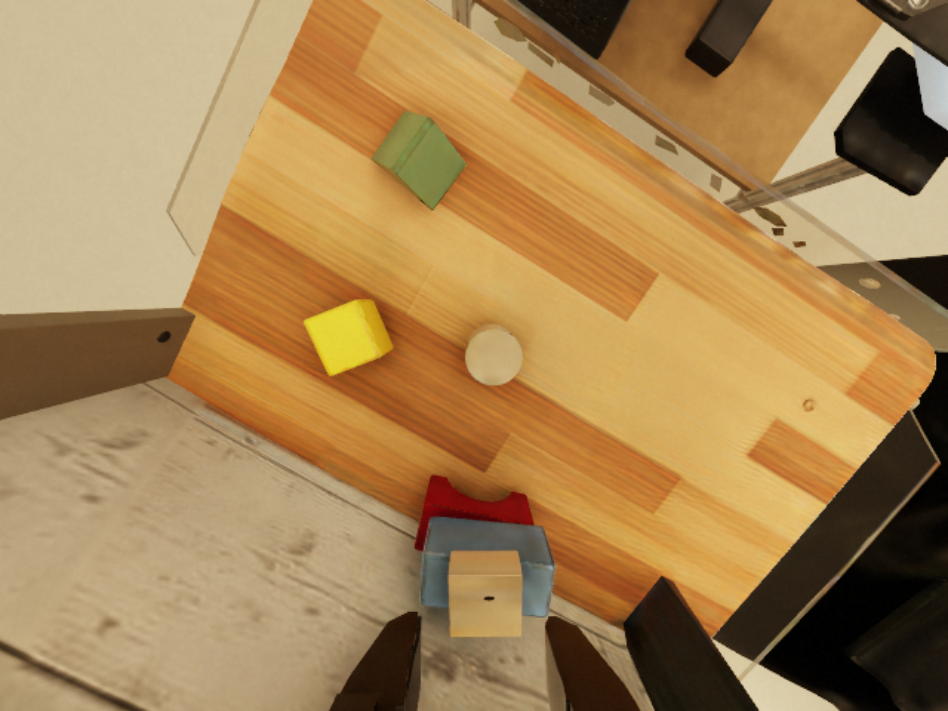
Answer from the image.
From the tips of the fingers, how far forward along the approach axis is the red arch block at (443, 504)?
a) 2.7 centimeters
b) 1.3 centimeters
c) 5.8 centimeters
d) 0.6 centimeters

c) 5.8 centimeters

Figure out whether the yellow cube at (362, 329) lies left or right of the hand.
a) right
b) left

b) left

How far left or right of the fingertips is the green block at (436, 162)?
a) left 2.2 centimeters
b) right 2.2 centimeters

a) left 2.2 centimeters

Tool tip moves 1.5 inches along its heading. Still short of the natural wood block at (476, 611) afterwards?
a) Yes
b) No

b) No

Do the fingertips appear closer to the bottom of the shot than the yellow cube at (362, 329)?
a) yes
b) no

a) yes

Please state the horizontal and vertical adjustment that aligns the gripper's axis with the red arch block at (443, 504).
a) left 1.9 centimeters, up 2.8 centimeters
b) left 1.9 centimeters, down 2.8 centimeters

a) left 1.9 centimeters, up 2.8 centimeters

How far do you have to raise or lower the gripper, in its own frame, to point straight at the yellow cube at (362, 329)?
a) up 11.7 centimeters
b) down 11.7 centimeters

a) up 11.7 centimeters

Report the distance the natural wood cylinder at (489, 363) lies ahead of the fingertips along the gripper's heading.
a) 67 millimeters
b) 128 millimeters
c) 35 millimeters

c) 35 millimeters

